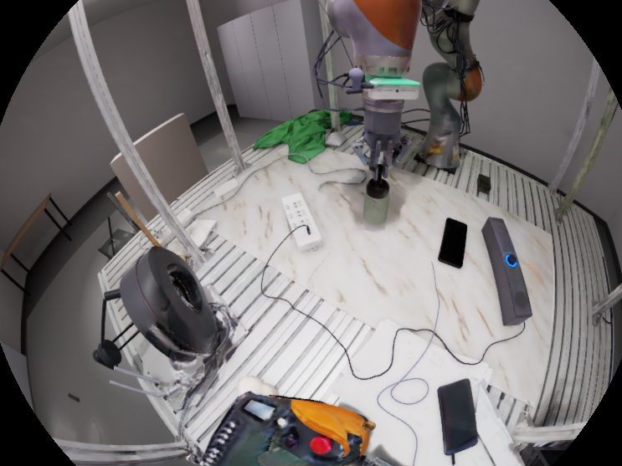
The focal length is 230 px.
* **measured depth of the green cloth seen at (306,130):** 104.1cm.
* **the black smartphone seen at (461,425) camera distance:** 26.2cm.
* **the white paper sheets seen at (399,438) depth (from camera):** 28.2cm.
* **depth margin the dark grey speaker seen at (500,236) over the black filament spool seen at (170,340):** 17.1cm.
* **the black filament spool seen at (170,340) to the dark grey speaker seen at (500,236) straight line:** 80.0cm.
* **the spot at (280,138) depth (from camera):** 104.5cm.
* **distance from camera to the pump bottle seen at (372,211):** 55.5cm.
